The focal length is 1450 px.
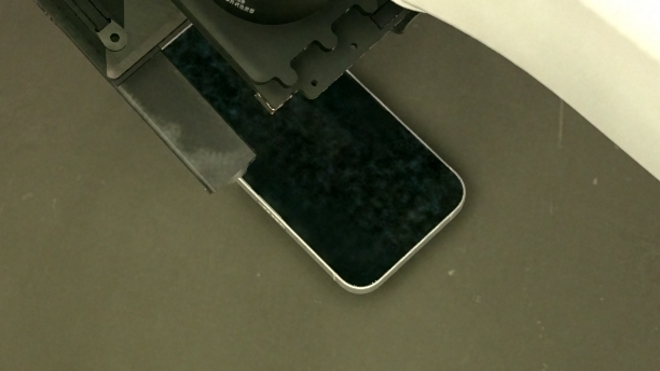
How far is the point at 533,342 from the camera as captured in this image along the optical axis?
2.037 feet

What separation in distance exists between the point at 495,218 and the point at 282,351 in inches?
4.36

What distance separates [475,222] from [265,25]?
0.565 ft

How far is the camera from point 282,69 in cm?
50.7

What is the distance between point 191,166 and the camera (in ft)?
1.687

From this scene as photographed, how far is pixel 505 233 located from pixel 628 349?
0.238 feet

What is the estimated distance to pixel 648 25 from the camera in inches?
10.61

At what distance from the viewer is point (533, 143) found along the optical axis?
0.650 metres

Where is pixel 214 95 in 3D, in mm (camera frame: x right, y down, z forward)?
(-52, -40, 647)

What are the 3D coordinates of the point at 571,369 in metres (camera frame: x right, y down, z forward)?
(0.103, 0.078, 0.617)

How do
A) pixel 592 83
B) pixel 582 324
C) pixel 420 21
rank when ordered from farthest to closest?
1. pixel 420 21
2. pixel 582 324
3. pixel 592 83

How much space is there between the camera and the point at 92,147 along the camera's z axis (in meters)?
0.650

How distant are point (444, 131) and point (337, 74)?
0.145m

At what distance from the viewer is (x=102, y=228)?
2.091 feet

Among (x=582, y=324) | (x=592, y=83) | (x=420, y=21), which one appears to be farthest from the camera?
(x=420, y=21)

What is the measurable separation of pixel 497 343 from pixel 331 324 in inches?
2.82

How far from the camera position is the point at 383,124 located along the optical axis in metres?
0.642

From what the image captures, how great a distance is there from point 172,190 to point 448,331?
0.448 feet

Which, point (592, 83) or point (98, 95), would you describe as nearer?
point (592, 83)

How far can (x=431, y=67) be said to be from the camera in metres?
0.662

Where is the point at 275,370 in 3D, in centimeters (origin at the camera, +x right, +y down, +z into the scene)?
(-2.3, 7.9, 61.7)

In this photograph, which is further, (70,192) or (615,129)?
(70,192)
